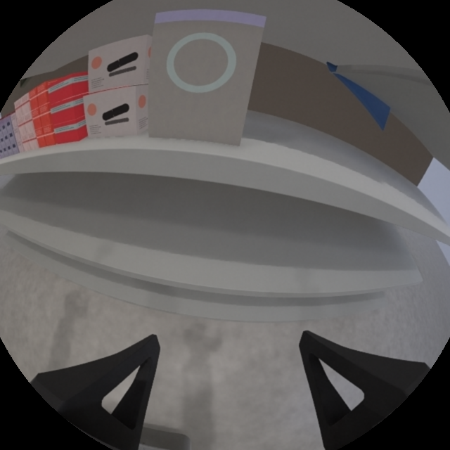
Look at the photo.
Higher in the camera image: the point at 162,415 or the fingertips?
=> the fingertips
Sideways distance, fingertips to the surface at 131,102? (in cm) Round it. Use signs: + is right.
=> -14
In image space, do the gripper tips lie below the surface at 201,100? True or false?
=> true
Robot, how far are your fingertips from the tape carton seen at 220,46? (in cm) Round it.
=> 28
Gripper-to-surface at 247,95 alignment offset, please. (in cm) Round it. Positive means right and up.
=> (2, 21)
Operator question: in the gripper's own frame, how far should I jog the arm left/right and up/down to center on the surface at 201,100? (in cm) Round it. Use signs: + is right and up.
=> (-3, 21)
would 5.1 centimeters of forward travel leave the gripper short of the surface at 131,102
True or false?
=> true
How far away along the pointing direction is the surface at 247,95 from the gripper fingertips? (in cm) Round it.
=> 11
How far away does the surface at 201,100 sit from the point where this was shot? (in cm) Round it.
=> 17
